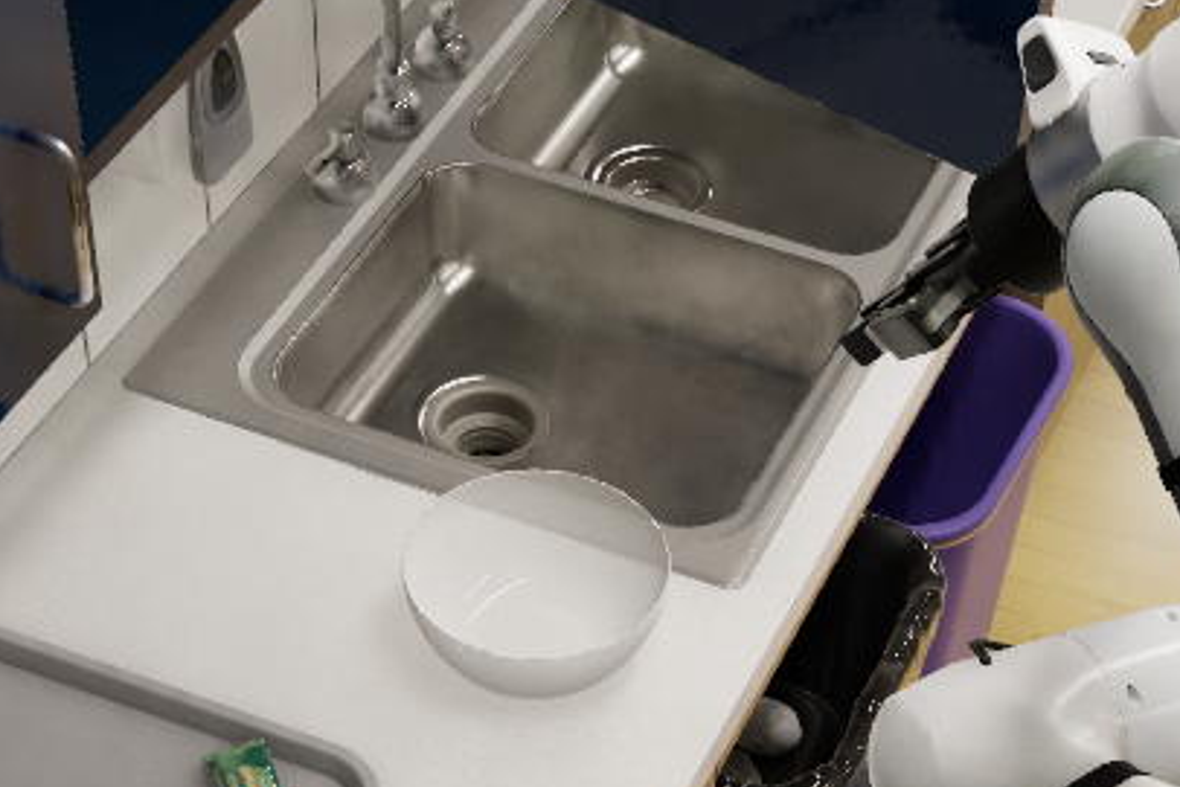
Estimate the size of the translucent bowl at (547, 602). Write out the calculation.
Physical span ≈ 19.8 cm
Opposite edges: (403, 585), (668, 585)
Apparent span = 668 − 403 = 265 px
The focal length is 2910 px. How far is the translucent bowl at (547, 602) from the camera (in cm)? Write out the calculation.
Distance = focal length × physical span ÷ apparent span = 2910 × 19.8 ÷ 265 = 217.4 cm
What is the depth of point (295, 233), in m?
2.55
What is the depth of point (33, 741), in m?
2.13
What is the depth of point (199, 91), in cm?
221.4
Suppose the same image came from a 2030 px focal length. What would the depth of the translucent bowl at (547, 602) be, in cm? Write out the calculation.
Distance = focal length × physical span ÷ apparent span = 2030 × 19.8 ÷ 265 = 151.7 cm
